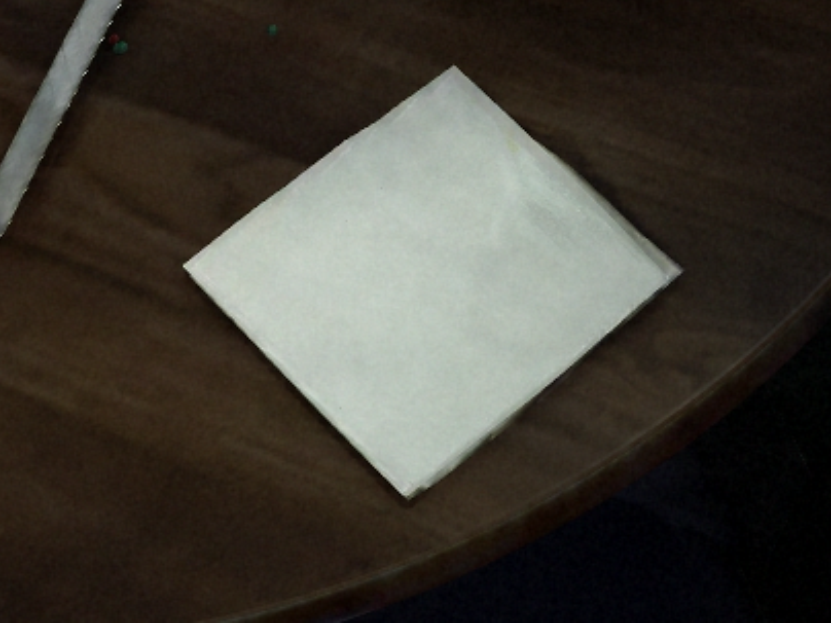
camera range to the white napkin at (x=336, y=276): 129 centimeters
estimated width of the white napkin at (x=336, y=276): 12 centimeters
